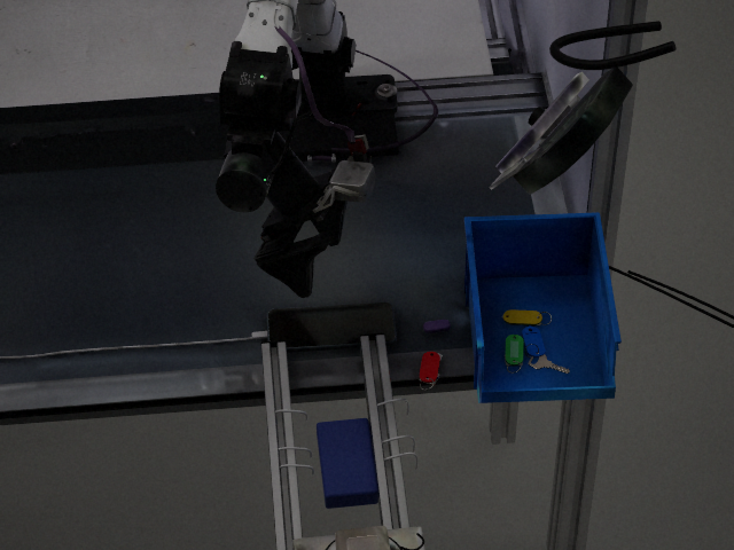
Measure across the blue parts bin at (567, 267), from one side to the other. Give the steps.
Physical size ≈ 18.3 cm
Opposite edges: (469, 310), (615, 304)
Apparent size = √((615 - 469)² + (310 - 304)²) = 146 px
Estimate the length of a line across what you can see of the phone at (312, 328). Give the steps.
Physical size ≈ 15.8 cm
Opposite edges: (267, 331), (395, 323)
Apparent size = √((395 - 267)² + (331 - 323)²) = 128 px
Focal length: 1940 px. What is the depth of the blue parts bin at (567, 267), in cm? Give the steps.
Depth = focal length · physical size / apparent size = 1940 · 18.3 / 146 = 243.2 cm
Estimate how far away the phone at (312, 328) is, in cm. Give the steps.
Depth = focal length · physical size / apparent size = 1940 · 15.8 / 128 = 239.5 cm
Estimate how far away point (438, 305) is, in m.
2.419
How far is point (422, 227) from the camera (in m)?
2.510
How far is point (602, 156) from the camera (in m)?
2.414
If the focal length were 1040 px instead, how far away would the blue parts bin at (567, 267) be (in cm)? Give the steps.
Depth = focal length · physical size / apparent size = 1040 · 18.3 / 146 = 130.4 cm
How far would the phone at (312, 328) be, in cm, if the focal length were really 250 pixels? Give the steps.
Depth = focal length · physical size / apparent size = 250 · 15.8 / 128 = 30.9 cm
